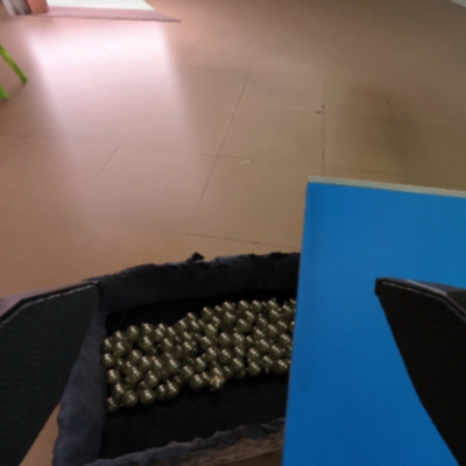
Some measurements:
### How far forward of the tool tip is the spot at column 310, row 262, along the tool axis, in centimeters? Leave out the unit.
10.9

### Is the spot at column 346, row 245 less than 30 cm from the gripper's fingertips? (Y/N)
Y

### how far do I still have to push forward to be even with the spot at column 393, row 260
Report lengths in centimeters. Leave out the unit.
11.0

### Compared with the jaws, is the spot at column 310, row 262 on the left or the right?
right

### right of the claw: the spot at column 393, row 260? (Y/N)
Y

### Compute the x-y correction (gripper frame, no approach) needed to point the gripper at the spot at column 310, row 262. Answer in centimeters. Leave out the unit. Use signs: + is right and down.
[4.5, 4.4]

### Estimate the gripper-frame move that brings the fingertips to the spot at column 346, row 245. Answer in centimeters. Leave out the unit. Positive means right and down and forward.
[7.3, 3.7, 12.2]

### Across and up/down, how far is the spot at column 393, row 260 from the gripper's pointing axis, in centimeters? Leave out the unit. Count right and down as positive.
[10.3, 4.3]

